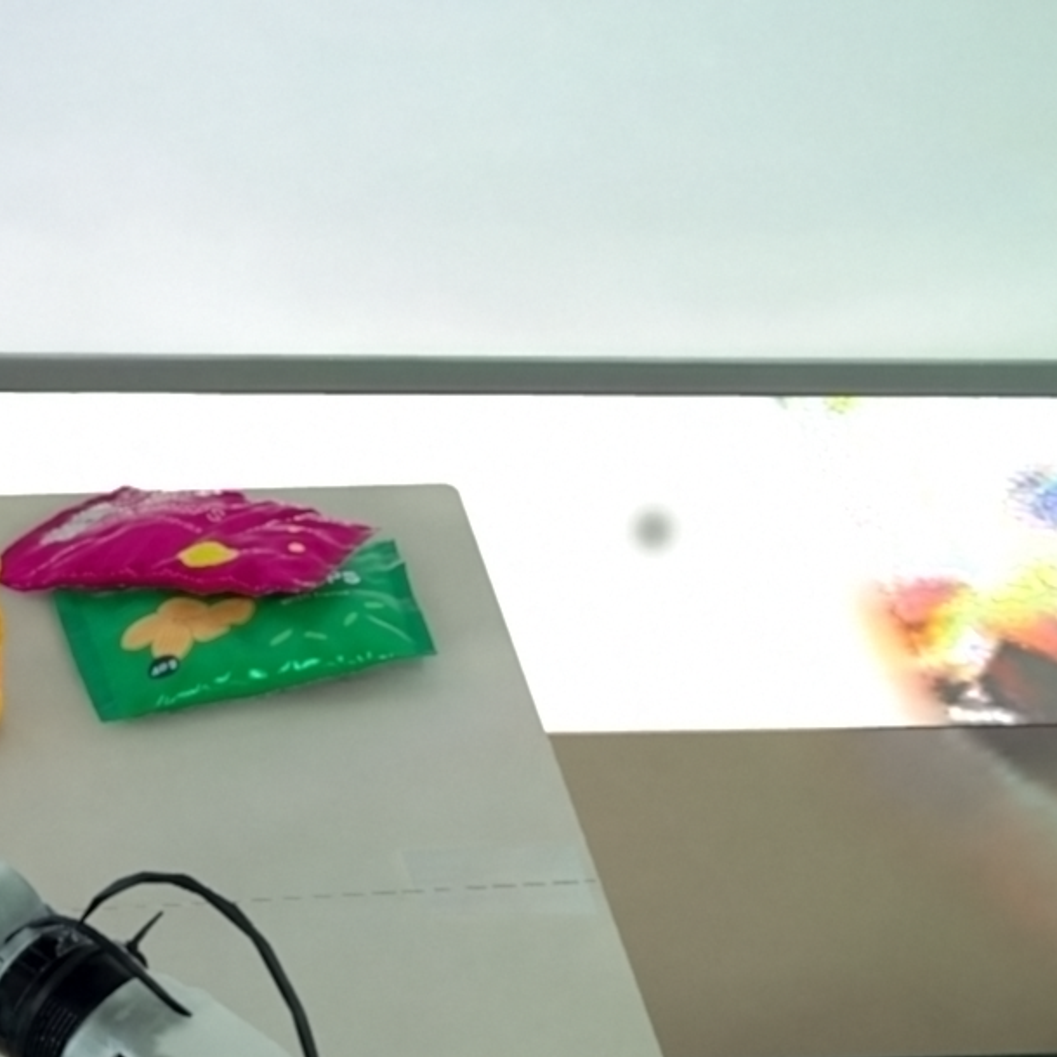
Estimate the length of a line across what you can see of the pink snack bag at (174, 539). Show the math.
Real size ≈ 21.5 cm
Edges: (17, 538), (367, 541)
Size in the image = √((367 − 17)² + (541 − 538)²) = 350 px
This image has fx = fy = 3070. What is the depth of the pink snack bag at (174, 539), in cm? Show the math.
Distance = focal length × real size / size in the image = 3070 × 21.5 / 350 = 188.6 cm
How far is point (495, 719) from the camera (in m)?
1.778
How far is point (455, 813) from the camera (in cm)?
170.8
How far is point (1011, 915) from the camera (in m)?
2.609
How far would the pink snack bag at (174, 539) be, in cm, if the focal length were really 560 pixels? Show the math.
Distance = focal length × real size / size in the image = 560 × 21.5 / 350 = 34.4 cm
